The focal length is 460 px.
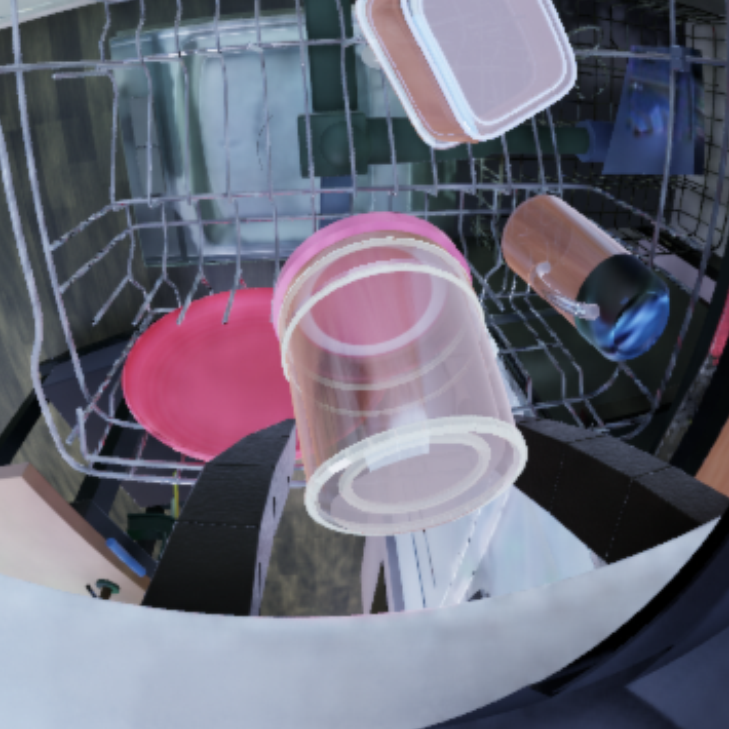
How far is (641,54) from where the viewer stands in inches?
9.50

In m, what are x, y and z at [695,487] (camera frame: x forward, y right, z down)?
(0.090, 0.079, 0.034)

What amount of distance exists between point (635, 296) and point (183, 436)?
299 millimetres

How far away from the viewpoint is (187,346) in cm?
36.3

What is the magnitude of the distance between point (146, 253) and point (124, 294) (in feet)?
1.40

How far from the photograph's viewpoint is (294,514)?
5.197 ft

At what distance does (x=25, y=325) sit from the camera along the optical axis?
1031mm

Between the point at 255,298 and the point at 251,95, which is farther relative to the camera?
the point at 251,95

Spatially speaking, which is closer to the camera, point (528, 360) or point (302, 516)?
point (528, 360)

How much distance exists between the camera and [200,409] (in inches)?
12.28

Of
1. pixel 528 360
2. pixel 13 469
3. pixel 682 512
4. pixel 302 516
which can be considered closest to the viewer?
pixel 682 512

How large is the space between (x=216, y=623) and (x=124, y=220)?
3.474 feet

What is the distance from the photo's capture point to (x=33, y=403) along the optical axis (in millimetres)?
893

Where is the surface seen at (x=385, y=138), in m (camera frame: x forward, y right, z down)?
(0.342, 0.022, -0.179)

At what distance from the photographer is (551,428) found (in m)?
0.14

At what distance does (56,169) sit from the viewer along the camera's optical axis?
803mm

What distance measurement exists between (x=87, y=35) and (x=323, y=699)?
107.3cm
